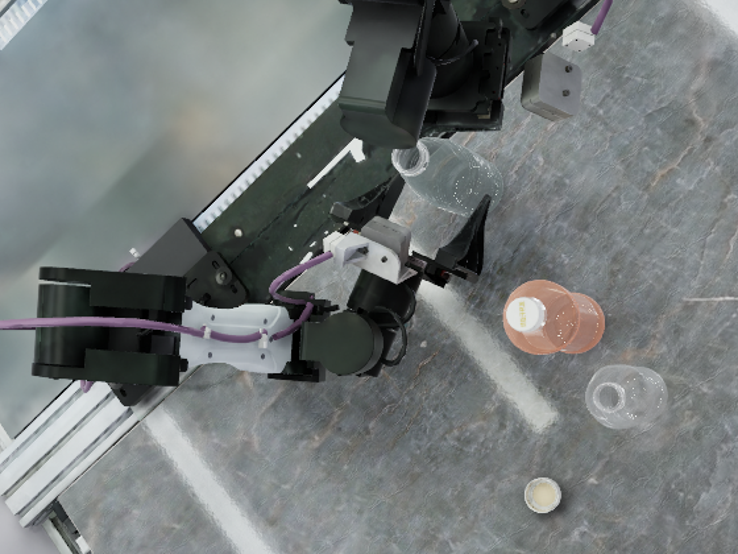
Q: Give the depth of the clear empty bottle @ <642, 388> relative to the camera.
A: It's 3.8 ft away.
Q: Which of these two is further from the camera: the white bottle cap @ <523, 314>, the spot at <235, 61>?
A: The spot at <235, 61> is the farther one.
Q: When you look at this photo, can you tell me which of the two, the orange bottle @ <583, 322> or the spot at <40, 157>, is positioned farther away from the camera that took it?
A: I'd go with the spot at <40, 157>.
Q: Of the two, the spot at <717, 71> and the spot at <79, 219>, which one is farther back?
A: That would be the spot at <79, 219>.
Q: Report the depth value at the spot at <368, 487>.
A: 4.5 ft, roughly.
Q: what is distance of the spot at <410, 459> to the camera
A: 4.5 ft or so.
Q: How far back from the lens is the spot at <718, 363>?
A: Around 4.1 ft.
Q: In three-dimensional space, how far apart are the spot at <410, 459> and the white bottle cap @ <523, 314>?
A: About 1.0 ft apart.
